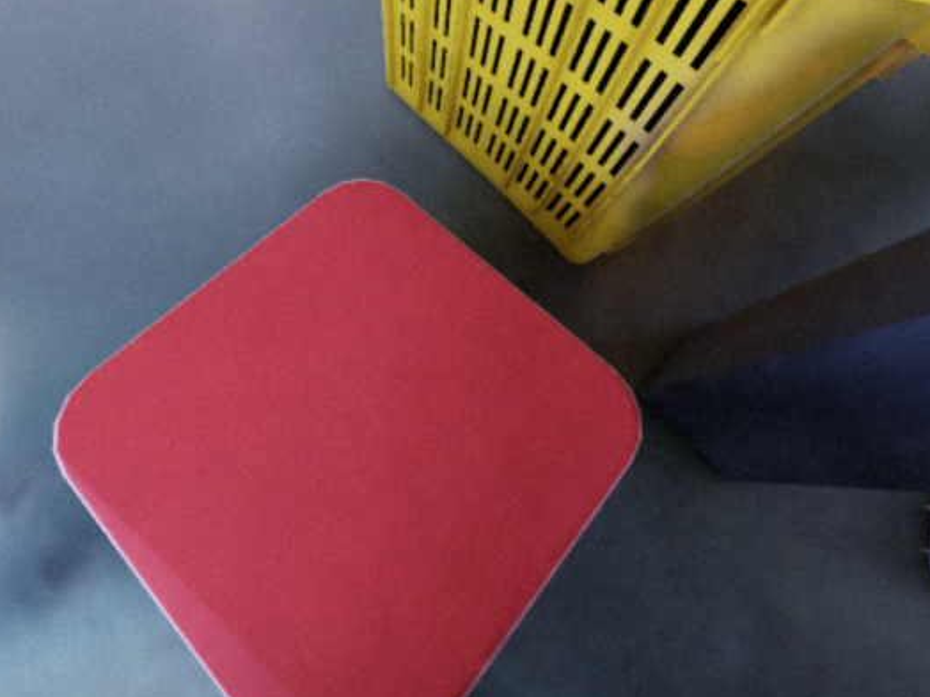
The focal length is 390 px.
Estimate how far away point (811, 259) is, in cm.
59.1
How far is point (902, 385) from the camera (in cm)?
26.9
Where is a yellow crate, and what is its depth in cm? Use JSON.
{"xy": [829, 23], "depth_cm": 23.1}
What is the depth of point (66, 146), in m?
0.602
